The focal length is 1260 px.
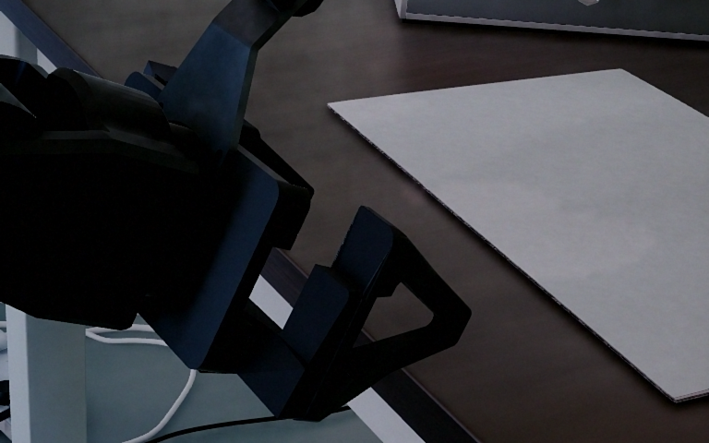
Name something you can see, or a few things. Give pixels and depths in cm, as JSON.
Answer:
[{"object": "thin rectangular slab", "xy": [562, 167], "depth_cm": 65.7}]

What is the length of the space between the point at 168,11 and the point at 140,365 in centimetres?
99.6

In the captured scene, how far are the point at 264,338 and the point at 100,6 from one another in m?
0.476

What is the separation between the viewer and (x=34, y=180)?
33.6cm

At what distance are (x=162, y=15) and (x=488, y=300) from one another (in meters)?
0.368

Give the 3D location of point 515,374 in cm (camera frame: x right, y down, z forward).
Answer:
(6.3, 6.0, 49.1)

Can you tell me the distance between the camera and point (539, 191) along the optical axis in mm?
629

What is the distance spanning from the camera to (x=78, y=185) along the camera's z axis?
1.129 feet

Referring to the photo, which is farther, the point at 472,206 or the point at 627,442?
the point at 472,206

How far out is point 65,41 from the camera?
2.475ft

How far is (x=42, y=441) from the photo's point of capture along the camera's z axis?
104.7cm

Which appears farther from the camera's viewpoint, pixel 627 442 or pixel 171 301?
pixel 627 442

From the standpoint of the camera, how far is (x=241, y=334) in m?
0.385

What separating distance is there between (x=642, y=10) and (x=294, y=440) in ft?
3.049

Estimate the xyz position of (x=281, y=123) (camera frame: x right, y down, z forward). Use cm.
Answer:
(-4.0, -5.3, 68.0)

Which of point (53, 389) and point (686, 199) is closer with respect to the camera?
point (686, 199)

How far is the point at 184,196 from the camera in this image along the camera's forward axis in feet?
1.202

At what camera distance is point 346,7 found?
0.860 metres
